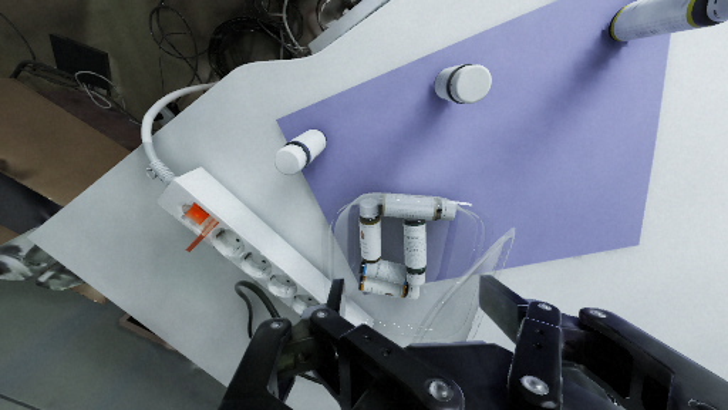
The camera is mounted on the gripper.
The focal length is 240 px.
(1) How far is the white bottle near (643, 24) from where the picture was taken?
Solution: Looks like 15.5 centimetres.
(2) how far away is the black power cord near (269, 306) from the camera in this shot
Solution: 24.5 centimetres.
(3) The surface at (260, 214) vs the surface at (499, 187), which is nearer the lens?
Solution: The surface at (499, 187) is closer.
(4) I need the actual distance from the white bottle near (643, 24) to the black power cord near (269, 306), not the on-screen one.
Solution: Close to 37.1 centimetres.
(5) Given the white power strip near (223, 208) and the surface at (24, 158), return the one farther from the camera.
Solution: The surface at (24, 158) is further.
